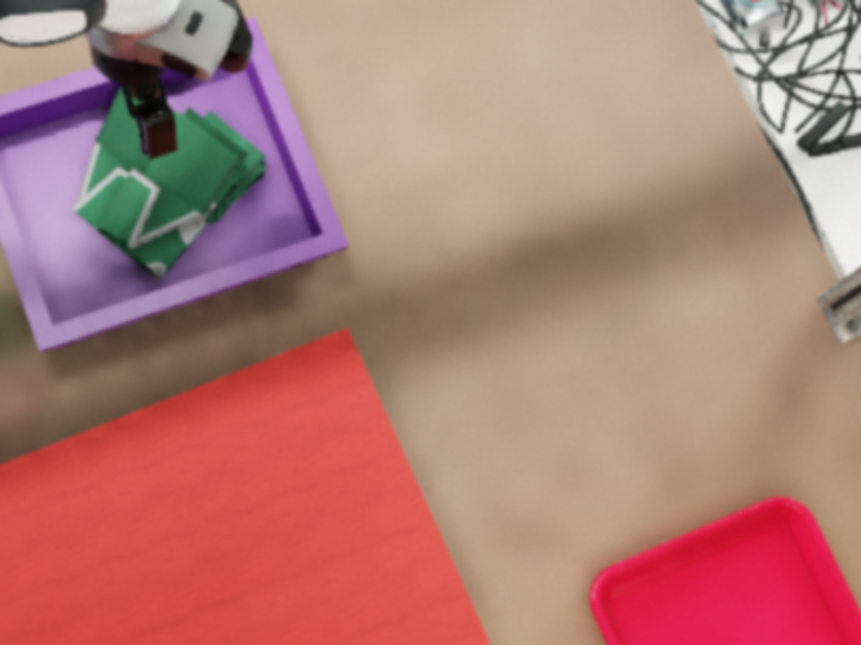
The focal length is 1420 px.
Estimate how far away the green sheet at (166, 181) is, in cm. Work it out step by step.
Real size ≈ 16.8 cm
Edges: (101, 128), (216, 221)
Size in the image = √((216 − 101)² + (221 − 128)²) = 148 px
Depth = focal length × real size / size in the image = 1420 × 16.8 / 148 = 161.2 cm
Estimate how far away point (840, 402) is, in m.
1.612
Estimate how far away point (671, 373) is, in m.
1.607
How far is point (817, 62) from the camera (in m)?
1.727
